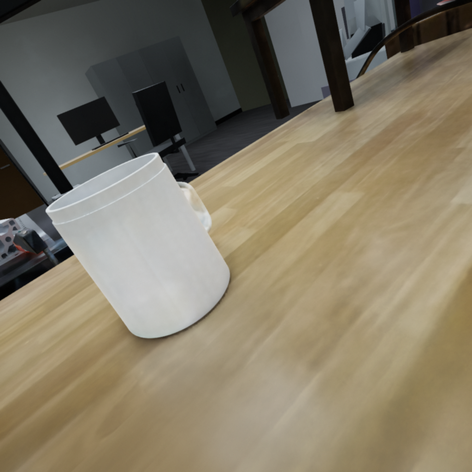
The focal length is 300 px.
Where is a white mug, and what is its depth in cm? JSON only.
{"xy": [150, 234], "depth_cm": 14.5}
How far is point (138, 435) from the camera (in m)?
0.122
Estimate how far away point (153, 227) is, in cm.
14.6
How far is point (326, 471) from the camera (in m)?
0.088
